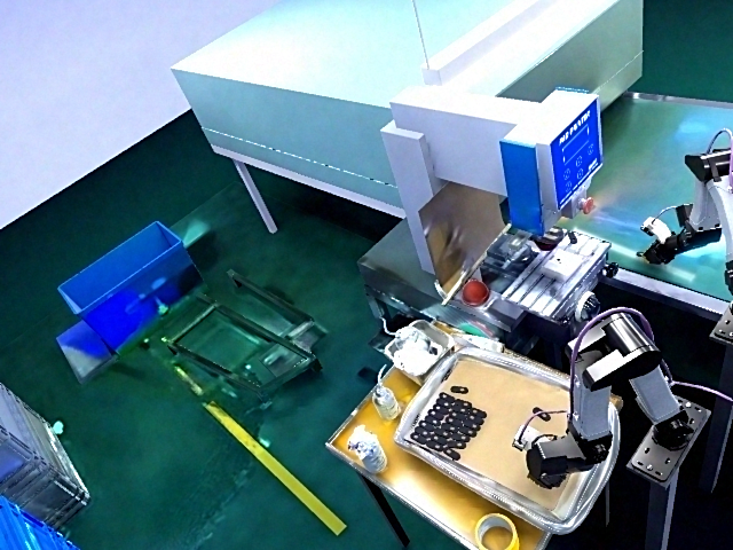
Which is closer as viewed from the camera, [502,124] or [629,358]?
[629,358]

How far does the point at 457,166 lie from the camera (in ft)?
4.850

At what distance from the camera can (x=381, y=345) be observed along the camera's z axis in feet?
6.323

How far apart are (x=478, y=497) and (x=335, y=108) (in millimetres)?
1508

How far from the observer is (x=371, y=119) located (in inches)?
82.78

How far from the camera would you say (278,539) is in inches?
87.93

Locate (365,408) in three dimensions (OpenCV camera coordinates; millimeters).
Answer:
(-2, 394, 1679)

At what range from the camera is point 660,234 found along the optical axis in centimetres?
166.1

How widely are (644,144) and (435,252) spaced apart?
43.46 inches

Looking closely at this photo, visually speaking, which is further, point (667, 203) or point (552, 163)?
point (667, 203)

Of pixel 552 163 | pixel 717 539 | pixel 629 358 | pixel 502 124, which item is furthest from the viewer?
pixel 717 539

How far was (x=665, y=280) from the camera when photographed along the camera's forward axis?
1.693 metres

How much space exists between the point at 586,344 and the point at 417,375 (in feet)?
2.232

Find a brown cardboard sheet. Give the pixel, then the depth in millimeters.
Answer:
(495, 387), 1530 millimeters

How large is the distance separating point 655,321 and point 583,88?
1.047 m

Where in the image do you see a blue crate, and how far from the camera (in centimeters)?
[29,542], 160.4 centimeters

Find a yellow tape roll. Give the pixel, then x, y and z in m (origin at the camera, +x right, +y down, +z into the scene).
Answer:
[485,523], at (0.273, 0.571, 1.308)

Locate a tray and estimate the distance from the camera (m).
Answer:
[566,520], 1.245 m

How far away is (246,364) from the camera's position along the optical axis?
117.17 inches

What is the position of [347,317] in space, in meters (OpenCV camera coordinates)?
(-0.100, 0.228, 3.012)

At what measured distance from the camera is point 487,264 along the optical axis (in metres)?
1.669
